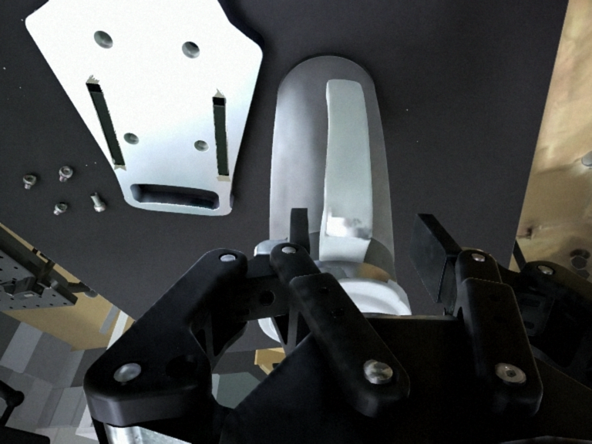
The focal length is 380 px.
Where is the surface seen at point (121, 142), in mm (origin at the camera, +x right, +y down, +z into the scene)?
(-180, -81, 388)

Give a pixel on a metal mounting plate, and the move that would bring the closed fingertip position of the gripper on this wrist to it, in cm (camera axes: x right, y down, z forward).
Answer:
(126,95), offset (-18.3, -11.9, 17.5)

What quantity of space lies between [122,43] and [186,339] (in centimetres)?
30.9

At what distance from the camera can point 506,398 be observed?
67 mm

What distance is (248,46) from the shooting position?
0.307 m

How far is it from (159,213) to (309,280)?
44.7cm

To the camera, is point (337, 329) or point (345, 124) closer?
point (337, 329)

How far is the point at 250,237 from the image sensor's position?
53.7 cm

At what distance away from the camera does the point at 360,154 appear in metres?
0.194

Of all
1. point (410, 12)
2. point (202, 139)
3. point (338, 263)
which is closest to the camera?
point (338, 263)

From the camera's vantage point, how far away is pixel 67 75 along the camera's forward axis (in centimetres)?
33.2

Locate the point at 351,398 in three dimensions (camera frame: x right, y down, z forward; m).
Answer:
(0.010, 0.033, 0.070)

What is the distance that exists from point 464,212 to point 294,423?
47.1cm

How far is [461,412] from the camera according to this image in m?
0.071

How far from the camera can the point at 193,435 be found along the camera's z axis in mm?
72

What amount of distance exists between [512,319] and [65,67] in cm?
38.0

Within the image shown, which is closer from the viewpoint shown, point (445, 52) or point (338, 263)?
point (338, 263)

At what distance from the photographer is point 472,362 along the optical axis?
0.258 feet
